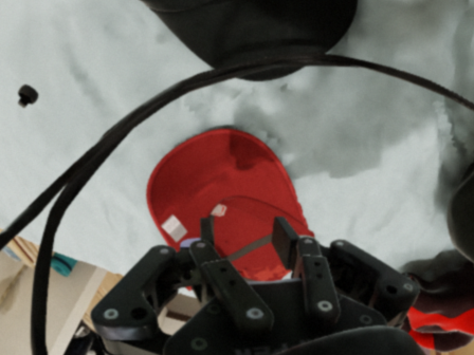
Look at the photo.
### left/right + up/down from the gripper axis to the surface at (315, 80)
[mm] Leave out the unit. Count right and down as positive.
[63, -111]

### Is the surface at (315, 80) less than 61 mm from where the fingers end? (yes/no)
No.

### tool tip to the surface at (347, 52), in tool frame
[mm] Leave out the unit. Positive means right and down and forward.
[90, -140, 20]

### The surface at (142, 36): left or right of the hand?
left

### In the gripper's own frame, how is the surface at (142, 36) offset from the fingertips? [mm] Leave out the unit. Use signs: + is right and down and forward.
[-84, -161, 75]

